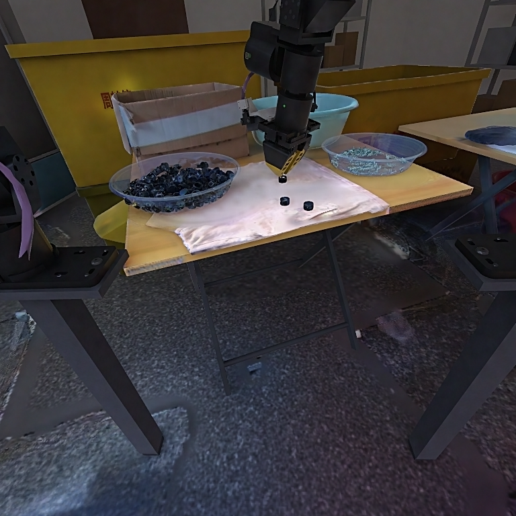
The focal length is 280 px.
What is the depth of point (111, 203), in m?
1.047
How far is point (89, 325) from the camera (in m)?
0.429
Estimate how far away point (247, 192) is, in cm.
54.3
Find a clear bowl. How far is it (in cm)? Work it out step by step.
Position in the image: (351, 165)
Edges: (328, 154), (424, 154)
Size in pixels = 424 − 328 = 96 px
True size ≈ 17.8 cm
Distance = focal length × true size ÷ size in pixels = 280 × 17.8 ÷ 96 = 51.9 cm
